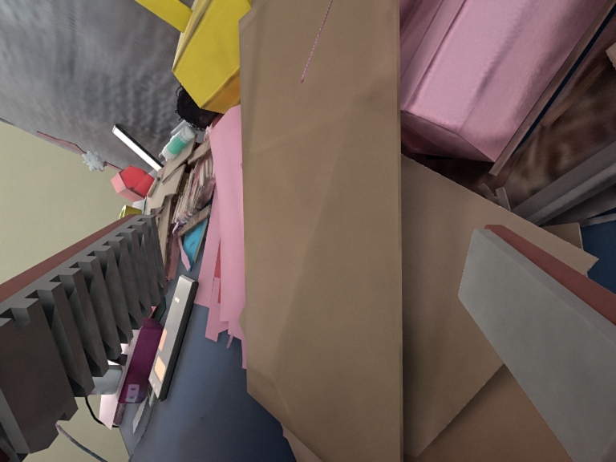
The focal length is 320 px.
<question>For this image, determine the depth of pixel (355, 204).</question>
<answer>16.9 centimetres.</answer>
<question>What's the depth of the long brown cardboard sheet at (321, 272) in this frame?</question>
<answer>19.1 centimetres.</answer>
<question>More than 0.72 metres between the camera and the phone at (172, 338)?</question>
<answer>No.</answer>
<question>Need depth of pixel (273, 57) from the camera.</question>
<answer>23.2 centimetres.</answer>
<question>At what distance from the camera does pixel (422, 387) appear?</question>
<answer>15.0 centimetres.</answer>
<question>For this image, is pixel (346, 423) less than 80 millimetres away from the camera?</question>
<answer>No.</answer>
